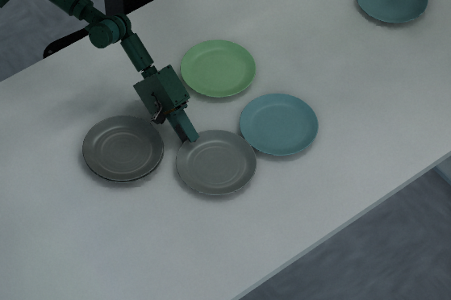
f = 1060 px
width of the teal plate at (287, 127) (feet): 0.6
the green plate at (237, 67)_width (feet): 0.6
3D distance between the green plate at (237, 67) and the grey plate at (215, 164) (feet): 1.0
